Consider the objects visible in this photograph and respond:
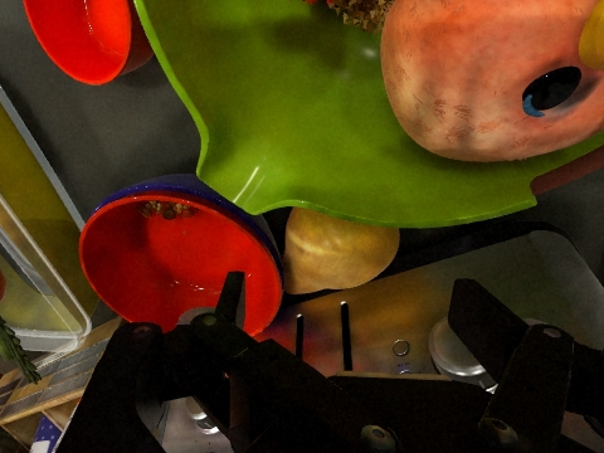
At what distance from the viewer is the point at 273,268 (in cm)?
23.8

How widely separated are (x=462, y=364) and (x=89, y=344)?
1.152ft

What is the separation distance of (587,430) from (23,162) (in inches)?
12.77

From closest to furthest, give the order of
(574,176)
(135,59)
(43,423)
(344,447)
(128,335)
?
1. (344,447)
2. (128,335)
3. (574,176)
4. (135,59)
5. (43,423)

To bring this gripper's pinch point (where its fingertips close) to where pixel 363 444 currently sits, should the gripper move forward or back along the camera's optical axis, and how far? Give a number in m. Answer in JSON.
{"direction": "back", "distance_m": 0.104}

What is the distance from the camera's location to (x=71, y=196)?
0.283 m

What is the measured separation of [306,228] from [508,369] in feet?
0.457

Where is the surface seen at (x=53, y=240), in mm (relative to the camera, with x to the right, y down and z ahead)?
(-177, 10, 257)

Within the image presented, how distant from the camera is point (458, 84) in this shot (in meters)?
0.127

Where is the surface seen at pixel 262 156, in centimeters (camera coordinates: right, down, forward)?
(-1.8, -3.2, 17.2)

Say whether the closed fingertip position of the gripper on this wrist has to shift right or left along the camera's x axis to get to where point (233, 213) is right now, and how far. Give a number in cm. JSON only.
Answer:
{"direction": "left", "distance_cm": 5.8}

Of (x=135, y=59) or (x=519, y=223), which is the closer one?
(x=135, y=59)

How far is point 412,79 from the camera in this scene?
0.137 meters

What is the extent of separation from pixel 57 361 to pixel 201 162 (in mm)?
377

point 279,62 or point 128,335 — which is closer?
point 128,335

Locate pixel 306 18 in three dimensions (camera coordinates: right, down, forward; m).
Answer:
(0.002, -0.100, 0.185)

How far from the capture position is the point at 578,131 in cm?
13.9

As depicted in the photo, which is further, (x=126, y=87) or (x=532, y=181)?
(x=126, y=87)

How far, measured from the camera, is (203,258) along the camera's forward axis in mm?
297

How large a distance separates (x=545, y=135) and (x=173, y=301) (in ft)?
0.891

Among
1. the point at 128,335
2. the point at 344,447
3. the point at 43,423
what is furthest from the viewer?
the point at 43,423

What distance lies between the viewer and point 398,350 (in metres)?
0.220

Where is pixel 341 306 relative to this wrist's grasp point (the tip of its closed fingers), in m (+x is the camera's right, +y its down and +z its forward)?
(0.009, 0.028, 0.093)

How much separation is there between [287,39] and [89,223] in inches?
6.23

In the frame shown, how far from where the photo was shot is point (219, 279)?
0.313 m

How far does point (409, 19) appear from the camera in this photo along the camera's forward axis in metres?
0.136

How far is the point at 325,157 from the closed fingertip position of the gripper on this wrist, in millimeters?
60
